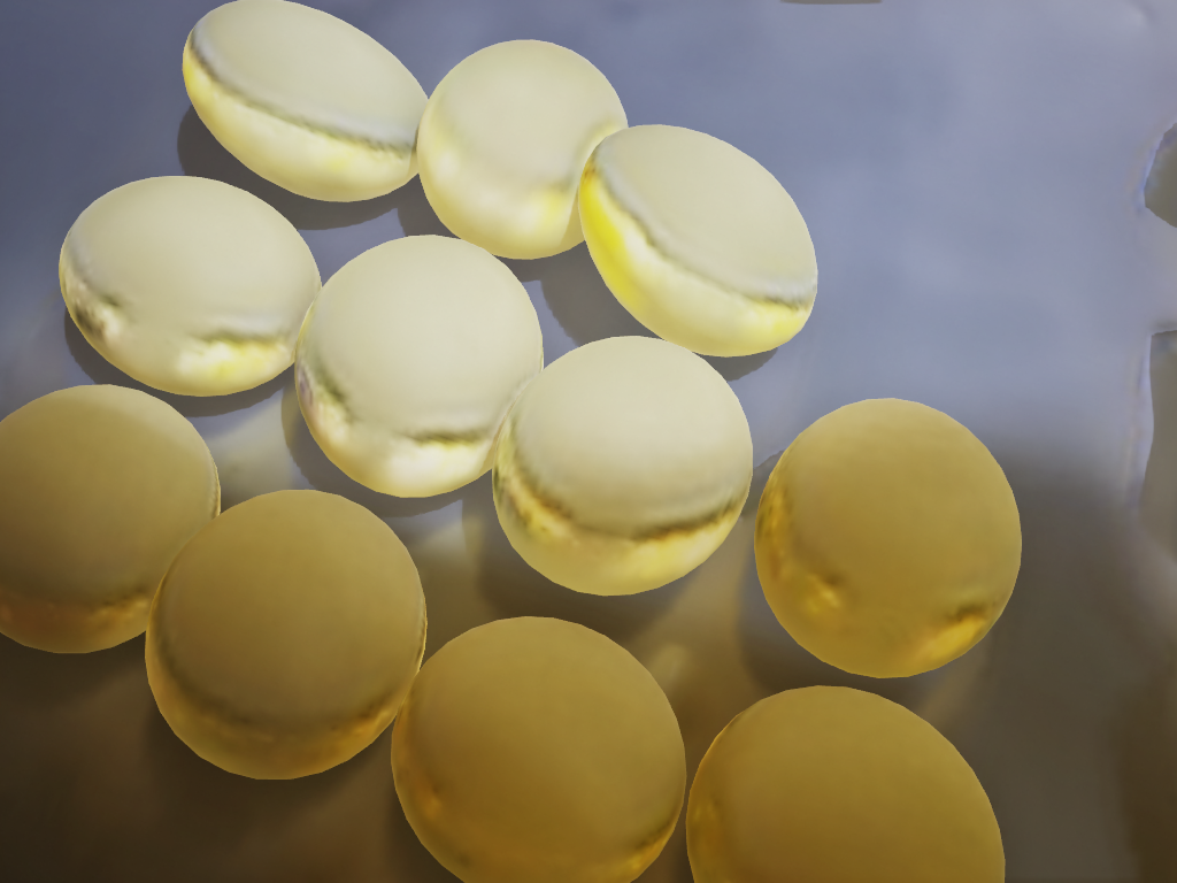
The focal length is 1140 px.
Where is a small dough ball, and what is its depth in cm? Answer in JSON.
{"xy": [170, 268], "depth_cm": 19.0}
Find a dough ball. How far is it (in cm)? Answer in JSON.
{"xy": [317, 580], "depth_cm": 16.5}
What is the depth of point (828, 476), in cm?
17.1
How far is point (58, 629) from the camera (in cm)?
17.4
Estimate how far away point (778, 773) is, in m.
0.15
